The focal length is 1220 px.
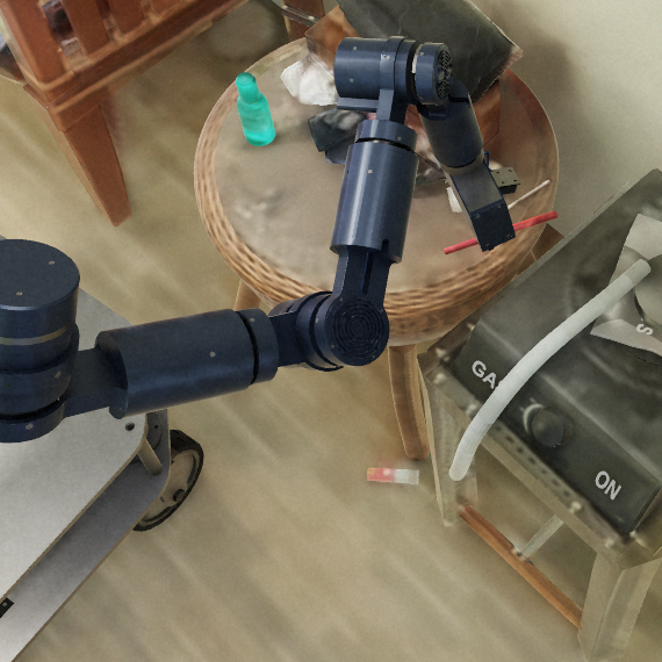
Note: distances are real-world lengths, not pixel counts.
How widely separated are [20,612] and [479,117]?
90.2 cm

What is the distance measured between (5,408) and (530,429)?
0.653 m

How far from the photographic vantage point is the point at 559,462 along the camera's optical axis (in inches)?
56.98

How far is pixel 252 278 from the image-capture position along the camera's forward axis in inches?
66.48

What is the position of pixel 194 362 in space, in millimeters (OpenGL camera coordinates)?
(-122, -28, -1146)

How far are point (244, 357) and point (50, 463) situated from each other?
0.567 metres

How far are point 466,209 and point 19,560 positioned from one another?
0.718 m

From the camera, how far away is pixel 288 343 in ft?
4.032

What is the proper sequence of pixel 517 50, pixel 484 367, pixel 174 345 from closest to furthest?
pixel 174 345, pixel 484 367, pixel 517 50

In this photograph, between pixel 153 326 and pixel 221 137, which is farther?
pixel 221 137

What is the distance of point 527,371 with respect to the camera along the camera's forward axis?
1423 millimetres

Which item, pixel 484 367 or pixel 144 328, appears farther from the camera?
pixel 484 367

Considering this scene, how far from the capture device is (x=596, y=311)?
1.430 m

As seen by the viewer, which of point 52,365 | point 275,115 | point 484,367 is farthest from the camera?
point 275,115

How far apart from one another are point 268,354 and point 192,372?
80mm

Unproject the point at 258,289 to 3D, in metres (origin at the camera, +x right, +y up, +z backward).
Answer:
(-0.096, 0.057, -1.693)

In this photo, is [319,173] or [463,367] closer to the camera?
[463,367]

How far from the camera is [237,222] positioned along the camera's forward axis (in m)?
1.732

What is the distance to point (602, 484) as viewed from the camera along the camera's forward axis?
1411mm

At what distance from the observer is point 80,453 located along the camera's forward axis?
164.6cm

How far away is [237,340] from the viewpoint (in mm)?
1169

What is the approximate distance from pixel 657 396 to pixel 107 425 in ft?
2.361

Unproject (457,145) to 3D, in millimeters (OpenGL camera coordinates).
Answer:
(134, 198, -1291)
